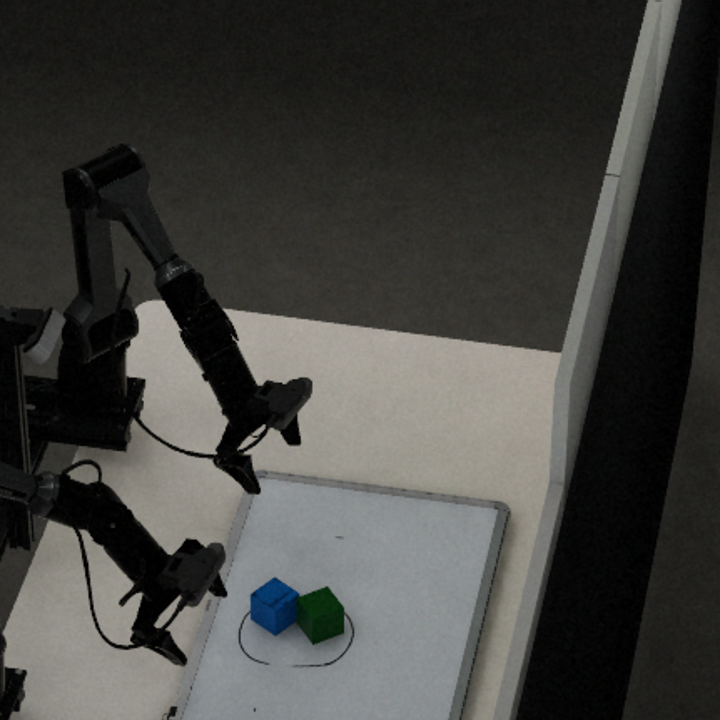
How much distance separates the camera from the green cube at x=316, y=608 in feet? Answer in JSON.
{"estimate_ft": 14.5}
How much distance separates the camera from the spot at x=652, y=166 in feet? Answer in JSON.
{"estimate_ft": 14.4}
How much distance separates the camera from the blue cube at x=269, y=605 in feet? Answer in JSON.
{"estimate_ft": 14.5}
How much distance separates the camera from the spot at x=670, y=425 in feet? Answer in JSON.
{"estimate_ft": 18.4}
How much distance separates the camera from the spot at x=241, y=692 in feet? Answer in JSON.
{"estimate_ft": 14.3}
